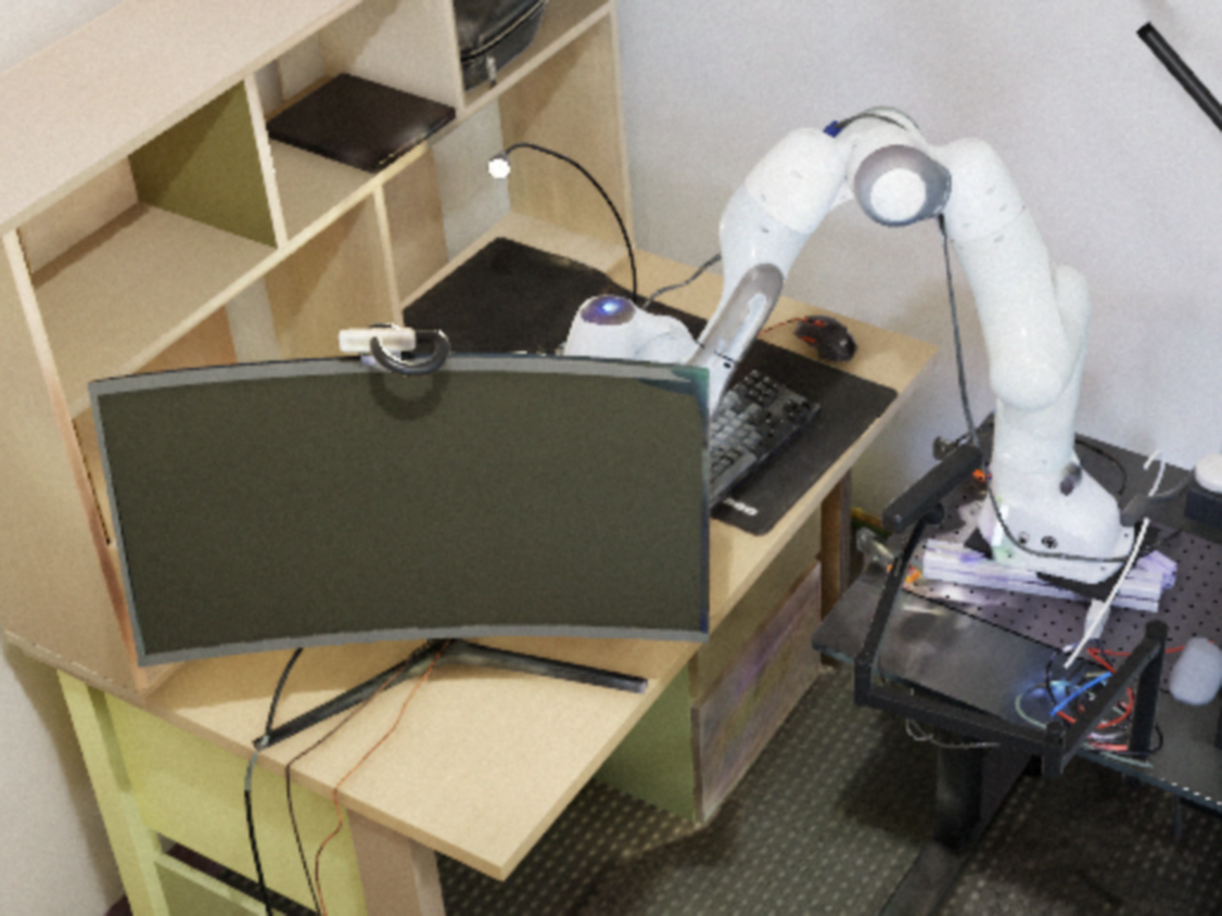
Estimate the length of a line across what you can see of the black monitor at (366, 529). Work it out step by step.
Actual size: about 72.1 cm
Opposite edges: (121, 566), (709, 478)
Size in the image = sqrt((709 - 121)^2 + (566 - 478)^2) = 595 px
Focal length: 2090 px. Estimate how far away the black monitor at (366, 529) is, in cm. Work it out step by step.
Depth = focal length * actual size / size in the image = 2090 * 72.1 / 595 = 253.3 cm
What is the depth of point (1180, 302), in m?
3.529
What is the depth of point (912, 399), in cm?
394.6
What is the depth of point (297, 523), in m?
2.555
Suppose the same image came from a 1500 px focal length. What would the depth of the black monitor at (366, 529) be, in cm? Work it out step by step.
Depth = focal length * actual size / size in the image = 1500 * 72.1 / 595 = 181.8 cm
